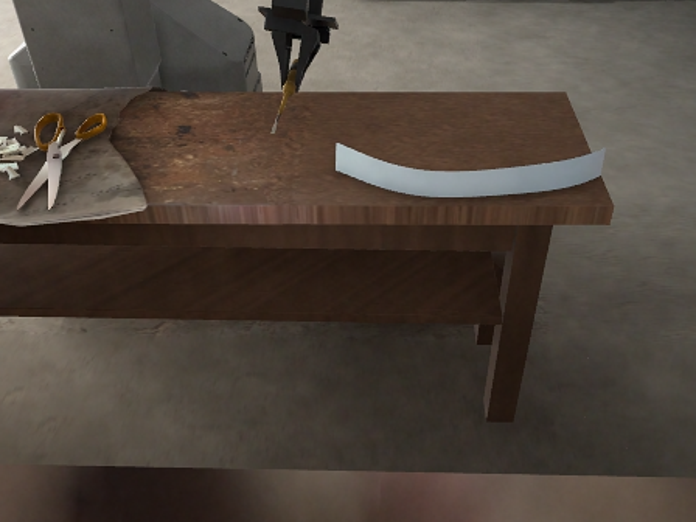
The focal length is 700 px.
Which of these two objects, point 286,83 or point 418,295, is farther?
point 418,295

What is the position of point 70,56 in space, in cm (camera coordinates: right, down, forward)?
(-48.5, -35.8, 123.9)

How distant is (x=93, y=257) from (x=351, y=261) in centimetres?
40.3

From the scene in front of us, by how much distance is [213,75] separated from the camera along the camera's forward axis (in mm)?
1428

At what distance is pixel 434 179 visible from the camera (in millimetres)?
856

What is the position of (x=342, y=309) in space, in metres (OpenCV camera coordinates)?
(-0.007, 0.070, 1.012)

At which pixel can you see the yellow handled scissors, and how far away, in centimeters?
(53, 154), 94.6 centimeters

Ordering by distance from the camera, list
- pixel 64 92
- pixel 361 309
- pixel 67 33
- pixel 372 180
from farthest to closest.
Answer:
pixel 67 33 → pixel 64 92 → pixel 361 309 → pixel 372 180

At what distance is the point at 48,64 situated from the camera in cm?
125.0

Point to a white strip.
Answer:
[535, 184]

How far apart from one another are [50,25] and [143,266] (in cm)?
46.5

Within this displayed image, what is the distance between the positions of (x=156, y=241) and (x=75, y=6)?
1.647 feet

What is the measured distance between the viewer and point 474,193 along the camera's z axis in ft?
2.853

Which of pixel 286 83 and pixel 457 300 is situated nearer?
pixel 286 83

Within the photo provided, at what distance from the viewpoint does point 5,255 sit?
1122 mm

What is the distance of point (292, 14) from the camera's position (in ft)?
2.824

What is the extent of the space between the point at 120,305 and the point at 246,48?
2.271 ft

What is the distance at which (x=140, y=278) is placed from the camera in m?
1.073

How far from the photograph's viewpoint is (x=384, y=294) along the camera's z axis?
103.5cm
